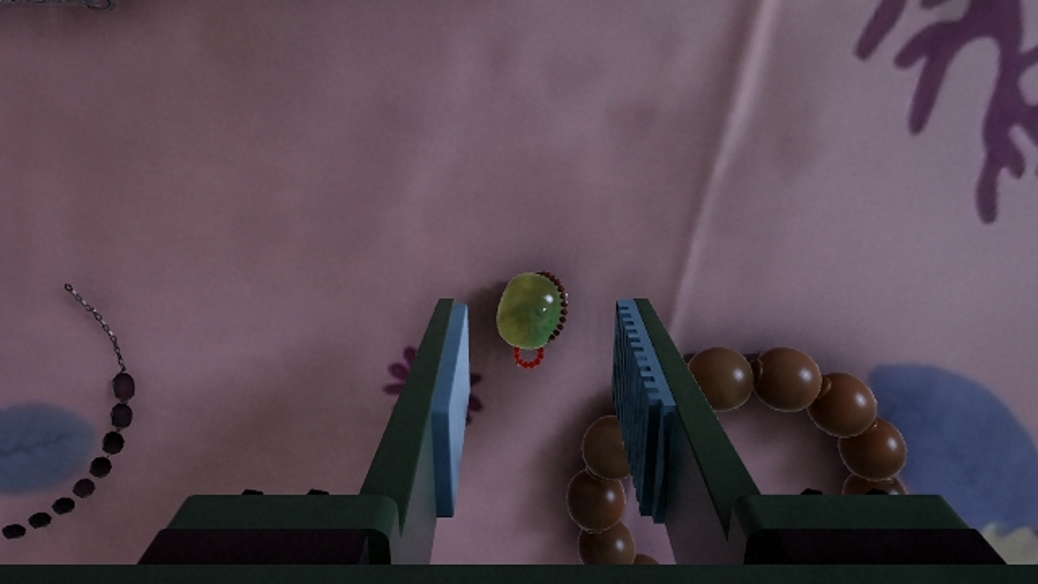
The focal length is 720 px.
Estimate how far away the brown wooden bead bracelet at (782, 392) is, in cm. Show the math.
Actual size ~ 5.9 cm
Endpoints: (713, 347), (901, 469)
Apparent size = sqrt((901 - 713)**2 + (469 - 347)**2) = 224 px
Depth = focal length * actual size / apparent size = 720 * 5.9 / 224 = 19.0 cm
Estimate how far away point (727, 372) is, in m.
0.17
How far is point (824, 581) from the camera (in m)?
0.07
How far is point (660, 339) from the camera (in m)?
0.14
